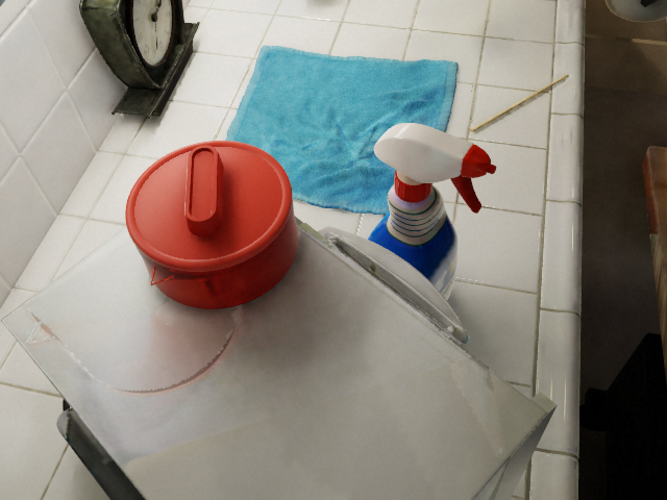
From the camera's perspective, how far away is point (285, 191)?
1.577 feet

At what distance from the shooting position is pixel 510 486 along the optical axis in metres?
0.51

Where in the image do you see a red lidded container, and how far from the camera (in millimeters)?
(198,211), 456 millimeters

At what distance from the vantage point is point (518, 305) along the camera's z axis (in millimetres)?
707

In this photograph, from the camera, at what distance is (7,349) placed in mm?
706

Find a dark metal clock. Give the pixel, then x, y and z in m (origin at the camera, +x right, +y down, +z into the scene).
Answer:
(134, 30), at (-0.250, -0.276, 0.826)

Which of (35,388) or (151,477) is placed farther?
(35,388)

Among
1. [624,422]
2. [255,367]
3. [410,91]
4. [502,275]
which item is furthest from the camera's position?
[624,422]

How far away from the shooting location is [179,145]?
0.88m

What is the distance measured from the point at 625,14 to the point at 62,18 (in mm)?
872

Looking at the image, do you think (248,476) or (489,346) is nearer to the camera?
(248,476)

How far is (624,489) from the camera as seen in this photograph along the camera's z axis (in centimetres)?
122.2

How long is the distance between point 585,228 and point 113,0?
5.048 ft

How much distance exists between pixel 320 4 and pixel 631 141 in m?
1.45

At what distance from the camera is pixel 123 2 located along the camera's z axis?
0.80 meters

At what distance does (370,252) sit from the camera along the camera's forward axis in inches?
20.54

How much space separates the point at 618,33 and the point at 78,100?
0.99 meters

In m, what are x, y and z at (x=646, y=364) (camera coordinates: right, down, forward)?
(0.582, 0.212, 1.215)

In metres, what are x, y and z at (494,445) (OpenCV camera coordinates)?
(0.103, 0.125, 0.419)
